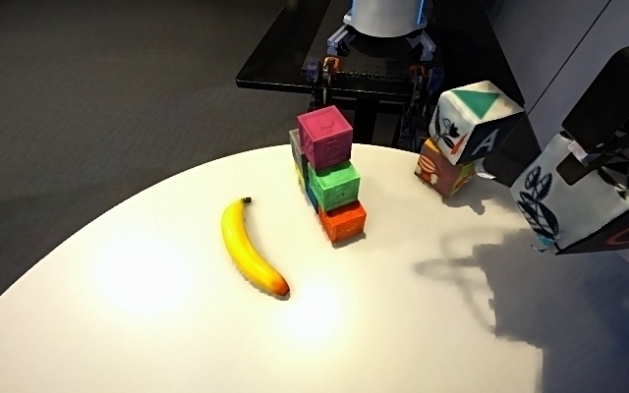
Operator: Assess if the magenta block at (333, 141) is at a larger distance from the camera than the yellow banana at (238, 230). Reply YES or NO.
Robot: NO
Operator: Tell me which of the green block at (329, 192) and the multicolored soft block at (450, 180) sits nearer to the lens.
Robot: green block
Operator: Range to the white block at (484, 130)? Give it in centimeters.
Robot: 35.1
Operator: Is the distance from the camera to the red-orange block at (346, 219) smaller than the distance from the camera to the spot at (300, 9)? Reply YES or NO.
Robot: YES
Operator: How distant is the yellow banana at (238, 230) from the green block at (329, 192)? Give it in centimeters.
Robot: 14.8
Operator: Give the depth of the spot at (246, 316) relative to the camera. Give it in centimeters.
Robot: 36.6
